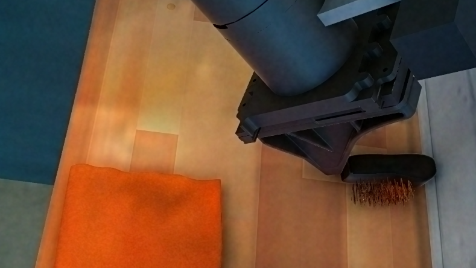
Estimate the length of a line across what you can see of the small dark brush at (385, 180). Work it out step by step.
Real size ~ 5.7 cm
Edge pixels: (342, 181), (430, 179)
Size in pixels = sqrt((430 - 342)**2 + (181 - 179)**2) = 88 px
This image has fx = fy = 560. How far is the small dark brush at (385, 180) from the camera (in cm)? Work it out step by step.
Distance = focal length * real size / size in pixels = 560 * 5.7 / 88 = 36.3 cm
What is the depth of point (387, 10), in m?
0.297
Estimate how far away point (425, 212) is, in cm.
38.8
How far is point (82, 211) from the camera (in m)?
0.365
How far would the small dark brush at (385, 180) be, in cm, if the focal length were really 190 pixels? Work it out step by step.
Distance = focal length * real size / size in pixels = 190 * 5.7 / 88 = 12.3 cm
